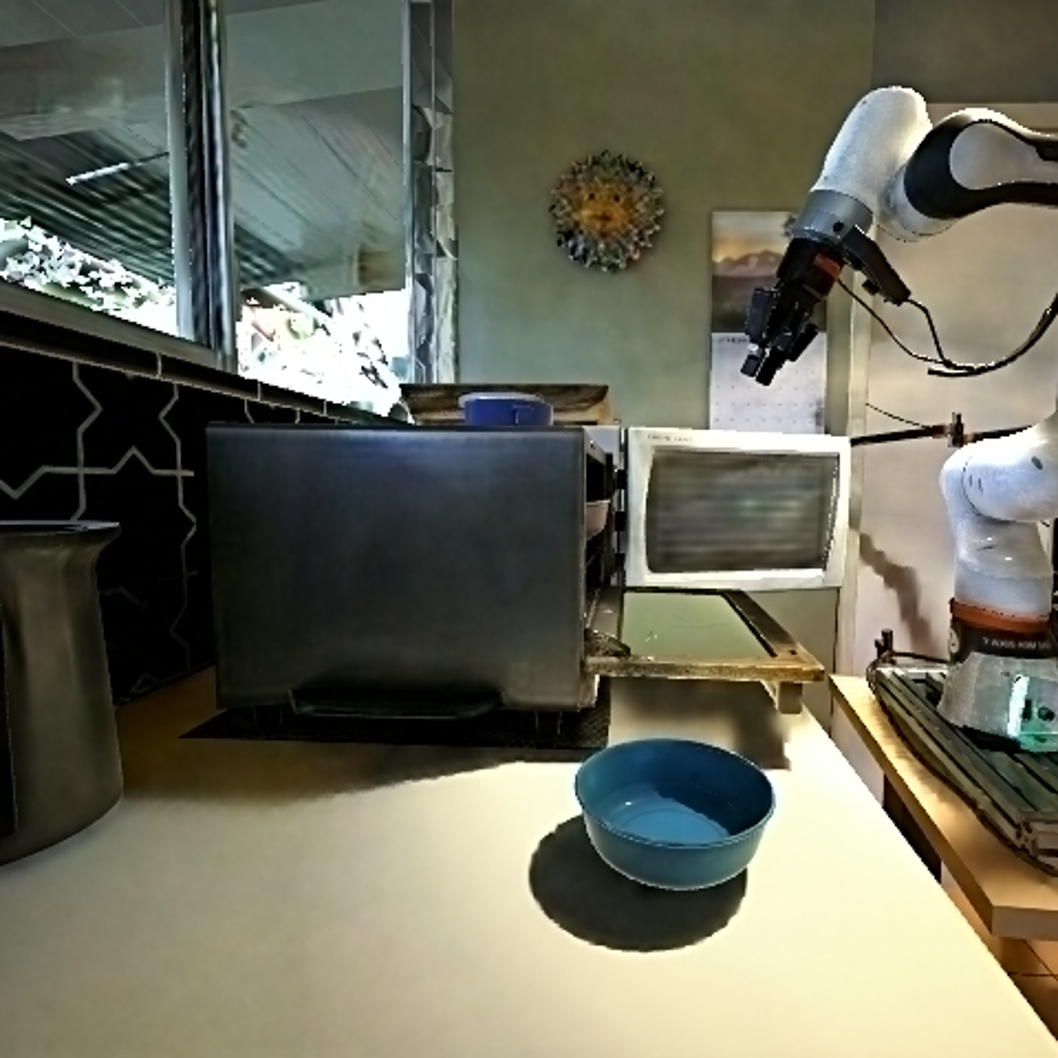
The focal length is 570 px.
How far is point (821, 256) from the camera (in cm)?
70.2
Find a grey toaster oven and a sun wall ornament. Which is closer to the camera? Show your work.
Grey toaster oven: at (369, 607), depth ~ 45.5 cm
Sun wall ornament: at (602, 225), depth ~ 146.8 cm
Comparison: 45.5 < 146.8
Closer to the camera: grey toaster oven
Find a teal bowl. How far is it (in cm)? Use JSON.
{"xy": [662, 785], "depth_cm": 38.5}
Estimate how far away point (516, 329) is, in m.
1.543
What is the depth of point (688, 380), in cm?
153.8
